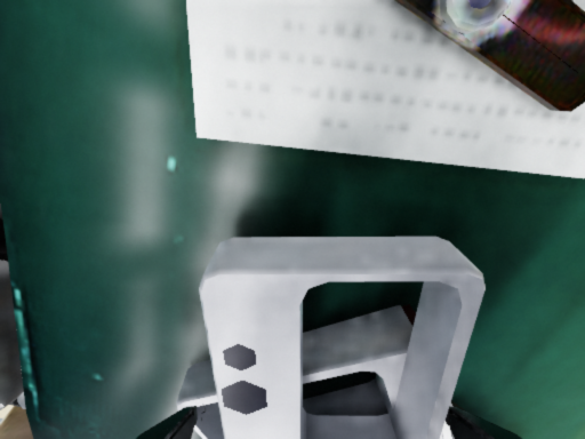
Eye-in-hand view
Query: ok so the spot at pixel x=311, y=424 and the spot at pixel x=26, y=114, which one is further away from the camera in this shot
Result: Probably the spot at pixel x=311, y=424.
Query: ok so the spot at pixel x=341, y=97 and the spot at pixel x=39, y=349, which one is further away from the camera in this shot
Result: Probably the spot at pixel x=39, y=349.
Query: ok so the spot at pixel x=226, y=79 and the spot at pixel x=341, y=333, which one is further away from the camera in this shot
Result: Probably the spot at pixel x=341, y=333.
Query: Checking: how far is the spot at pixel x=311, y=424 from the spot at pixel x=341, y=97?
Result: About 117 mm, straight-line.
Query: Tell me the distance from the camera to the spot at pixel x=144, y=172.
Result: The camera is 84 mm from the spot at pixel x=144, y=172.
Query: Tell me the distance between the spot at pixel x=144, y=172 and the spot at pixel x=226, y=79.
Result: I get 38 mm.
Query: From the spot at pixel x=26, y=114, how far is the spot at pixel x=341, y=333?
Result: I get 124 mm.
